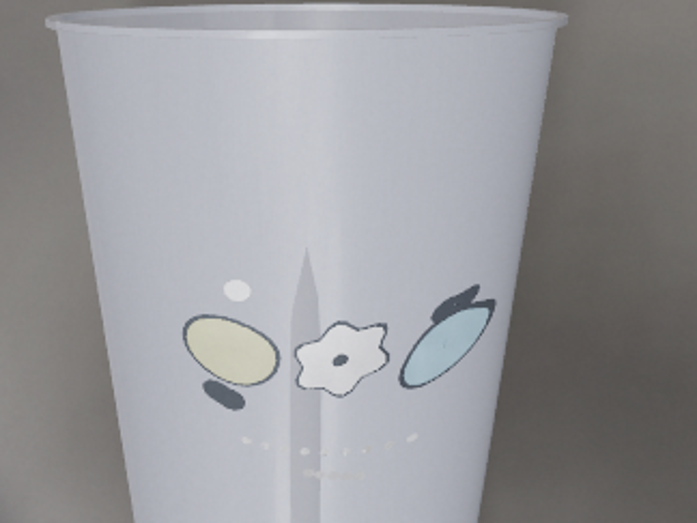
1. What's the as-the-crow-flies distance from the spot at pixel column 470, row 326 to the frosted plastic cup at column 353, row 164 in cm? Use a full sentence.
Going straight from the spot at pixel column 470, row 326 to the frosted plastic cup at column 353, row 164 covers 3.5 cm.
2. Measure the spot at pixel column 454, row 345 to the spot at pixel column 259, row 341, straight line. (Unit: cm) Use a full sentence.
The distance of the spot at pixel column 454, row 345 from the spot at pixel column 259, row 341 is about 3.1 cm.
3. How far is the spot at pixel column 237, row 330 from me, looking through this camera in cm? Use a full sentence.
The photo places the spot at pixel column 237, row 330 at a depth of 21.8 cm.
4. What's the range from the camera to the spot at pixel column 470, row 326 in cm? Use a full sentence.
The distance between the lens and the spot at pixel column 470, row 326 is 22.9 cm.
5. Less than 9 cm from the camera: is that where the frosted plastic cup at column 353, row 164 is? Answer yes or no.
no
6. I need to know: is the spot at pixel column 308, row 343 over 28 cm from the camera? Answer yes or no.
no
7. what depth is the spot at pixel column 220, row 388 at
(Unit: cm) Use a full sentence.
Seen from the camera, the spot at pixel column 220, row 388 lies at a depth of 22.3 cm.
